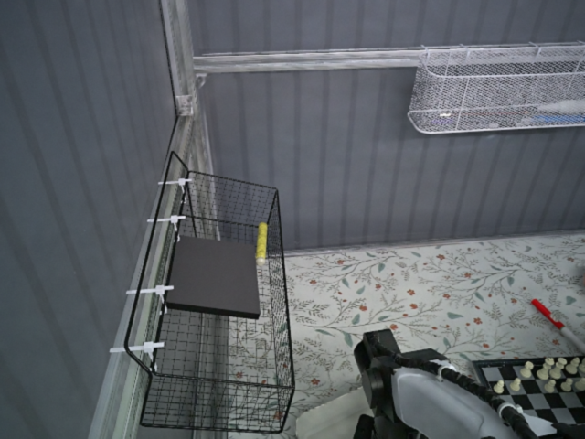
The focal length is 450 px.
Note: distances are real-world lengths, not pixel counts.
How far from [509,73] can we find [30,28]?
839 millimetres

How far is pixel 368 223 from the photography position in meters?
1.109

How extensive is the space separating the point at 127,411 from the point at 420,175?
83.5cm

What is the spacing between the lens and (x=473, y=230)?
1.151 metres

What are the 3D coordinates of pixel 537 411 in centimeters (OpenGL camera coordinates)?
(39.9, -31.3, -73.9)

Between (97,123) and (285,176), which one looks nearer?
(97,123)

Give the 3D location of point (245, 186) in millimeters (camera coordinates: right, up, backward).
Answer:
(-105, 74, -1005)

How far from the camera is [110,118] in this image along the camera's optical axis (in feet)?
1.451

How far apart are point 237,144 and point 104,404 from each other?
0.647 m

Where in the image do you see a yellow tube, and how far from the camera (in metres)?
[261, 257], 0.675 metres

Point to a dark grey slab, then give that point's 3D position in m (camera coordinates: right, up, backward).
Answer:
(198, 309), at (-0.119, -0.114, -0.575)

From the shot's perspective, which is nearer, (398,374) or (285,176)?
(398,374)

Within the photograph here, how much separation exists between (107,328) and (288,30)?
619mm

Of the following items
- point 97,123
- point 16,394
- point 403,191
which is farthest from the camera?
point 403,191

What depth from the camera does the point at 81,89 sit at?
1.223ft

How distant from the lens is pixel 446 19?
82.9 centimetres

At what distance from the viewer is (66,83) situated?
34.2 centimetres

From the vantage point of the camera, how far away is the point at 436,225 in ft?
3.710

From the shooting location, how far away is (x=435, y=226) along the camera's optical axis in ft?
3.715
